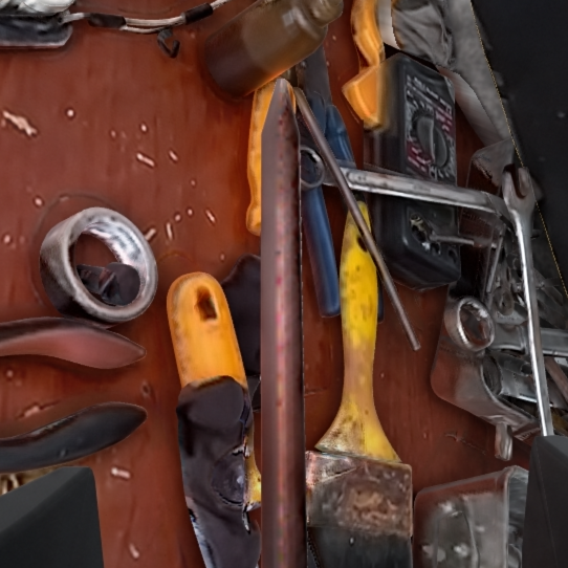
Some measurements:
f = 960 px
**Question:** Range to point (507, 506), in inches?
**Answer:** ~18.0 inches

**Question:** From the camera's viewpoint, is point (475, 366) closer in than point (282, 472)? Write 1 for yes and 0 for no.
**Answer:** 0

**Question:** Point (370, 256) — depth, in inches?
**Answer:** ~19.7 inches

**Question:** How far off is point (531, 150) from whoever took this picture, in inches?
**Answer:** ~20.9 inches

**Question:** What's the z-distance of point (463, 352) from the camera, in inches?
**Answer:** ~20.4 inches

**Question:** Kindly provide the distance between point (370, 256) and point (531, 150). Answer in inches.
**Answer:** ~4.5 inches

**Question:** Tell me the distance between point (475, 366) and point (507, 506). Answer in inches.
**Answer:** ~3.2 inches

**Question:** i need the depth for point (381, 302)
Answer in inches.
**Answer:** ~20.1 inches

